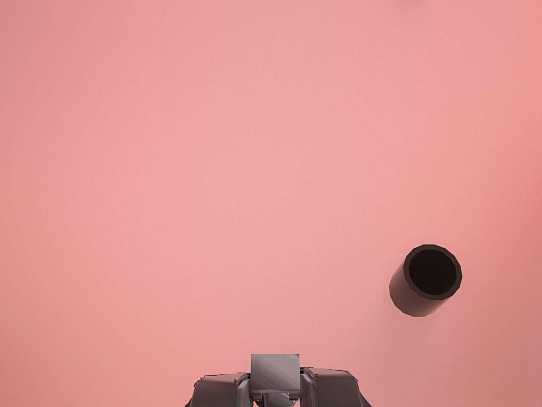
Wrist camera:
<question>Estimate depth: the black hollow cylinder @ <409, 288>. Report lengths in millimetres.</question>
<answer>About 139mm.</answer>
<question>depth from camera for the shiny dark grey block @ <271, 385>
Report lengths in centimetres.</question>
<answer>Looks like 11.3cm.</answer>
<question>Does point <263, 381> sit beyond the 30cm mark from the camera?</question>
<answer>No</answer>
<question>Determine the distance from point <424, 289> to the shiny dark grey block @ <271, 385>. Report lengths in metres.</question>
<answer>Straight line: 0.061m.</answer>
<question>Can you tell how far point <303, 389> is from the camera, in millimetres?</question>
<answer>About 107mm from the camera.</answer>
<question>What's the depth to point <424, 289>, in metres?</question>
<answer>Looks like 0.156m.</answer>
